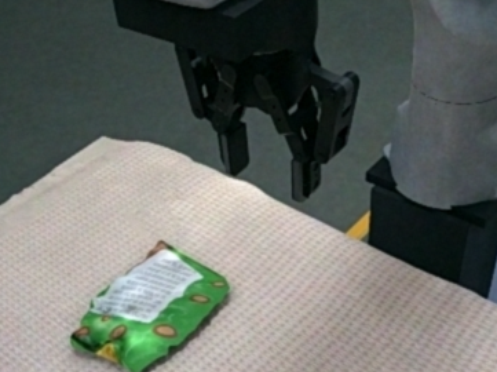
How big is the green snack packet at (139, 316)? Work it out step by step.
Actual size ≈ 15.5 cm
Edge pixels: (97, 353), (201, 264)
Size in pixels = √((201 − 97)² + (353 − 264)²) = 137 px
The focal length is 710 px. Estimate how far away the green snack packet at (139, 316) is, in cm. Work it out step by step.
Depth = focal length × actual size / size in pixels = 710 × 15.5 / 137 = 80.3 cm
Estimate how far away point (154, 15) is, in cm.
39.1
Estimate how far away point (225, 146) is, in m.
0.528
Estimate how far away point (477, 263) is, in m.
0.967
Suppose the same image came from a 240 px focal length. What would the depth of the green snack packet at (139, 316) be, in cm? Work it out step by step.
Depth = focal length × actual size / size in pixels = 240 × 15.5 / 137 = 27.2 cm
